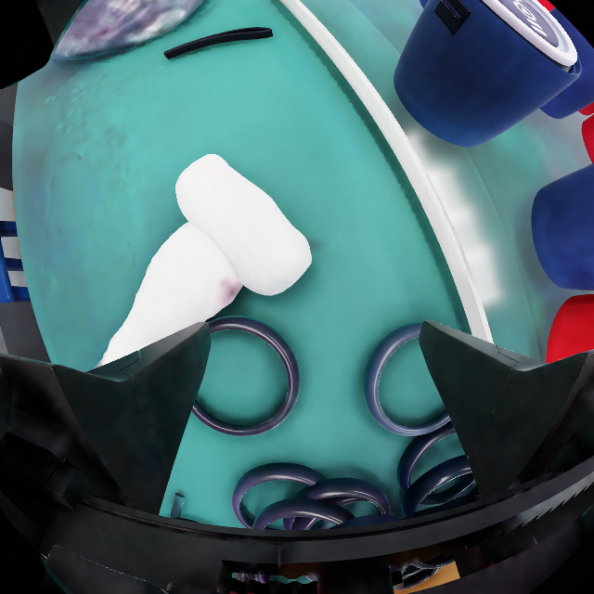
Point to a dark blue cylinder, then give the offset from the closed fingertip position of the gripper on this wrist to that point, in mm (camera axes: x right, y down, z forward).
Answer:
(467, 60), offset (71, -125, -27)

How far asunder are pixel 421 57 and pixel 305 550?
190 millimetres

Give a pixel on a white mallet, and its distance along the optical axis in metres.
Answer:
(220, 220), 0.136 metres

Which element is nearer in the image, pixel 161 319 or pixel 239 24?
pixel 161 319

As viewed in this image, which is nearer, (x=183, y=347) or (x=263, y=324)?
(x=183, y=347)

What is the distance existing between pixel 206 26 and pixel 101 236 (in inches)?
8.39

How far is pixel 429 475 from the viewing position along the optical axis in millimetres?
162

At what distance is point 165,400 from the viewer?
0.073m

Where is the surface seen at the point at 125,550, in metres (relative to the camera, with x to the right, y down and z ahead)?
(-0.028, 0.041, 0.028)

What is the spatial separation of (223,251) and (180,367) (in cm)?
7.7

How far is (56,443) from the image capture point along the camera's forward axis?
0.036 m

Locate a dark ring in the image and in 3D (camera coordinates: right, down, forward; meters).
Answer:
(290, 356), at (-0.004, 0.035, 0.168)

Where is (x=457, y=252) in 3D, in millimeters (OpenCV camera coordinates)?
(91, -25, 145)

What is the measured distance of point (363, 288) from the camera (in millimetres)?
180

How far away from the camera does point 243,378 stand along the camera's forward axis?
0.182m

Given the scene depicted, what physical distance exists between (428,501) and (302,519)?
0.333ft

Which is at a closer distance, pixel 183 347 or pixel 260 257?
pixel 183 347

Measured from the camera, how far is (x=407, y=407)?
18.2 cm

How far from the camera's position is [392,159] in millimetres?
177

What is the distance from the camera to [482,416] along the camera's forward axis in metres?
0.069
